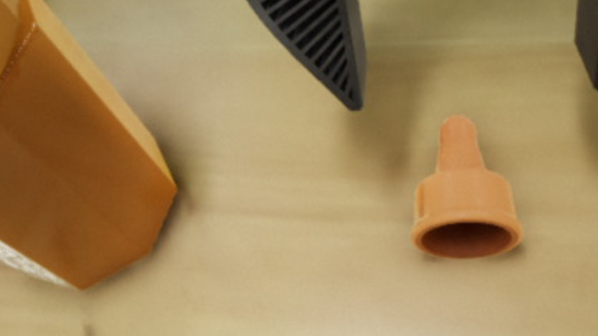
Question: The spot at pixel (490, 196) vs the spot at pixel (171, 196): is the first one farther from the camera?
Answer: nope

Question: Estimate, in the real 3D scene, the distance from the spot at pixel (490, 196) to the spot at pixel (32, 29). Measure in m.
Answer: about 0.132 meters

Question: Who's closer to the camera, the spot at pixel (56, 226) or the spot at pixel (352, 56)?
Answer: the spot at pixel (352, 56)

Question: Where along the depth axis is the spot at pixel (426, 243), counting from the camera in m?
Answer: about 0.203 meters

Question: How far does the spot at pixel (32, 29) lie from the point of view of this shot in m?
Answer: about 0.165 meters

